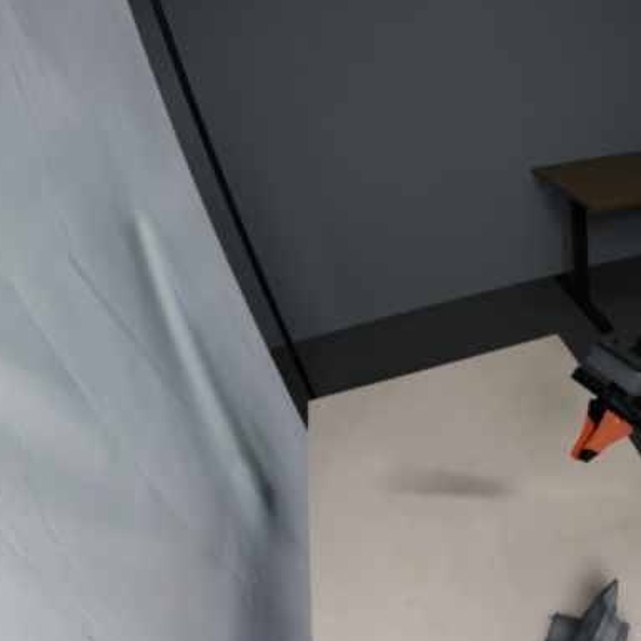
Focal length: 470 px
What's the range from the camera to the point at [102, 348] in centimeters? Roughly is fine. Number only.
61
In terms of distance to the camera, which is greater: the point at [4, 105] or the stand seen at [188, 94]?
stand seen at [188, 94]
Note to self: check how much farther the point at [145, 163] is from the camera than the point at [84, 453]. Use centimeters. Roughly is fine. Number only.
38
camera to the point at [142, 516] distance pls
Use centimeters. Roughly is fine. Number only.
57
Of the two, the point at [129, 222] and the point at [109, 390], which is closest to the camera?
point at [109, 390]
